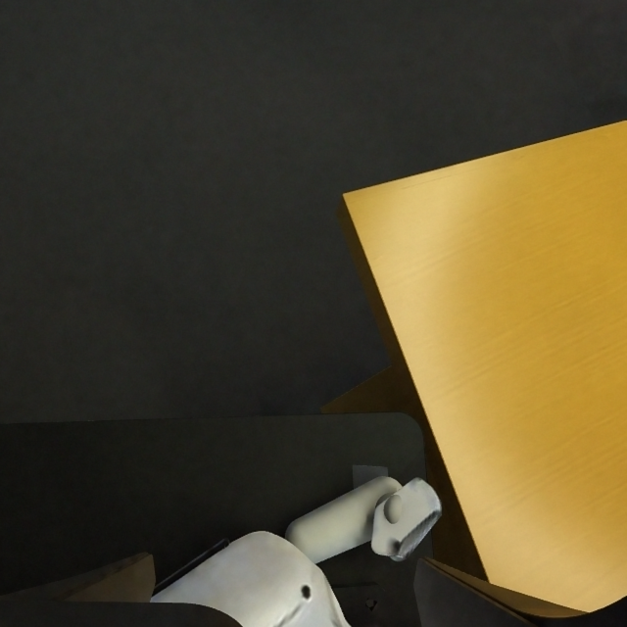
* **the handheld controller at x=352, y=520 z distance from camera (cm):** 37.2
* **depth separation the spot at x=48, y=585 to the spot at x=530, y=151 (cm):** 40.6
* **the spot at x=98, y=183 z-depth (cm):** 148.8
